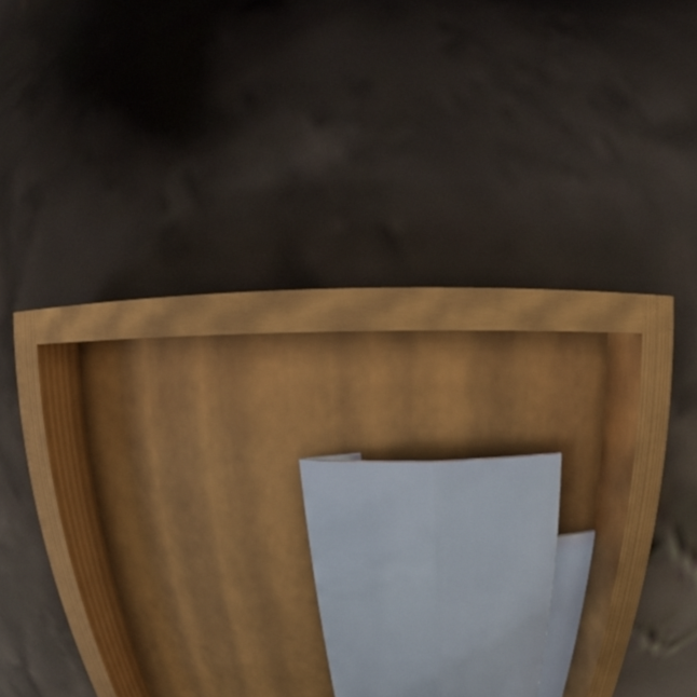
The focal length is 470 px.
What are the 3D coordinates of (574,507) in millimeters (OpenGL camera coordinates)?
(56, -39, -103)

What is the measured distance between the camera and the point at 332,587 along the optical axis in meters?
0.107

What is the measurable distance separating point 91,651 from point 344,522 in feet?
0.280

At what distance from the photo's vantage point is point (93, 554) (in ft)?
0.359

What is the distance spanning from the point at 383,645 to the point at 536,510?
0.175 feet

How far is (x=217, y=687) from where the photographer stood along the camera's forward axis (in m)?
0.116

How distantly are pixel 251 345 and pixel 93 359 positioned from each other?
0.045m

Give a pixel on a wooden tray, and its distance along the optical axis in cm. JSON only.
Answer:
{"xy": [626, 451], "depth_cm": 8.9}

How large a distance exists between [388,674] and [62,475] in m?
0.100

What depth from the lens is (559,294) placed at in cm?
8.4

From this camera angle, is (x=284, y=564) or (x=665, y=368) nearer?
(x=665, y=368)

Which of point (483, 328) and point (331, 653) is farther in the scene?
point (331, 653)

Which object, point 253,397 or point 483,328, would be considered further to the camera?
point 253,397

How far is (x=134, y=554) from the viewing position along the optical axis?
115 millimetres

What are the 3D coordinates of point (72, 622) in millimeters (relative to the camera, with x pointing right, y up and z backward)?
(-79, -73, -101)

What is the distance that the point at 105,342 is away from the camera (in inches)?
4.40

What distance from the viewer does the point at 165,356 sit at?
0.362 feet

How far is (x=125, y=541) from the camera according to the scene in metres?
0.115
